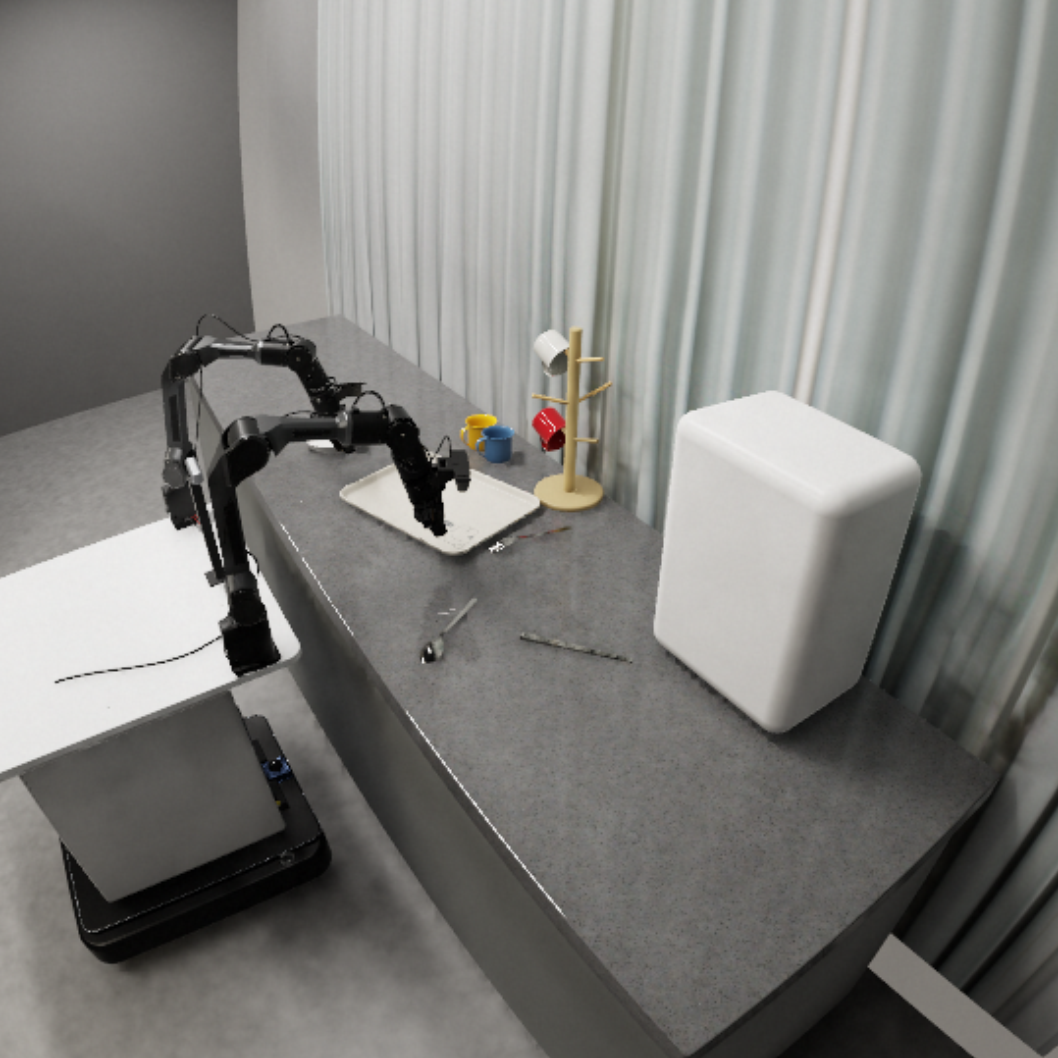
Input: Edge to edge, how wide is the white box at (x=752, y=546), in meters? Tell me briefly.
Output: 0.34 m
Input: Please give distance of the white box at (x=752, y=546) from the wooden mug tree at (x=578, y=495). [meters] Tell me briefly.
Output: Straight line: 0.71 m.
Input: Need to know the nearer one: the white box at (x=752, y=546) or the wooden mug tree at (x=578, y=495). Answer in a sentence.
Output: I'd say the white box.
